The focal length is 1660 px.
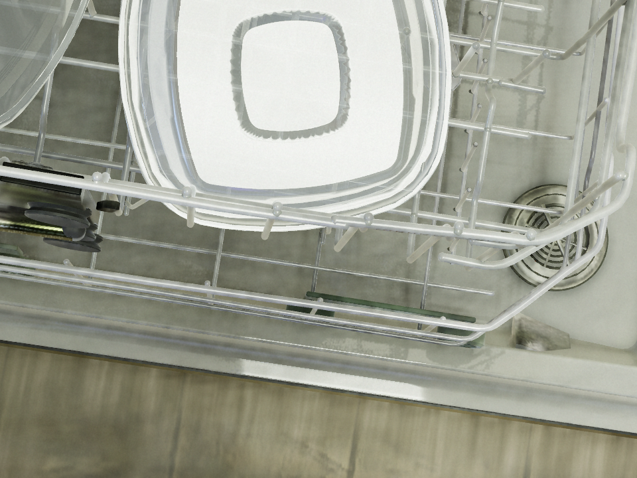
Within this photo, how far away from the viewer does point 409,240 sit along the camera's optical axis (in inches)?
36.54

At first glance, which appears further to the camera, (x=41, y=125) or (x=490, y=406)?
(x=490, y=406)

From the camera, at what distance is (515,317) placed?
4.201ft

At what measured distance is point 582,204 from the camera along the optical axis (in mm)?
832

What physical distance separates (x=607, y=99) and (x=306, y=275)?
29.4 cm

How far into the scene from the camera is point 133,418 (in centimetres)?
142.8

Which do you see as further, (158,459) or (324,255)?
(158,459)

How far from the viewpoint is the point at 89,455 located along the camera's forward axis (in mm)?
1421

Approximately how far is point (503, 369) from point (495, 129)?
35.8 cm

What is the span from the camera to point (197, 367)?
1.26 m

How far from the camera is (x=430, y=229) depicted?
2.438 feet

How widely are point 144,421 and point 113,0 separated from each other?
36.3 centimetres

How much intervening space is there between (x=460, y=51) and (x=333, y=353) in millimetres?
265

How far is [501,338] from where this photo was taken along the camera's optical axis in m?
1.27

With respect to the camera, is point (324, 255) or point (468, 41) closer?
point (468, 41)

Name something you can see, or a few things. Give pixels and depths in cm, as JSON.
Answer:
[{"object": "dishwasher rack", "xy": [326, 304], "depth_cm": 105.0}]

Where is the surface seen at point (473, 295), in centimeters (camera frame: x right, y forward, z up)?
(12.0, 128.6, -4.4)

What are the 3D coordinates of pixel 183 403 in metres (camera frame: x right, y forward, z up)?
(-0.116, 1.432, -0.142)
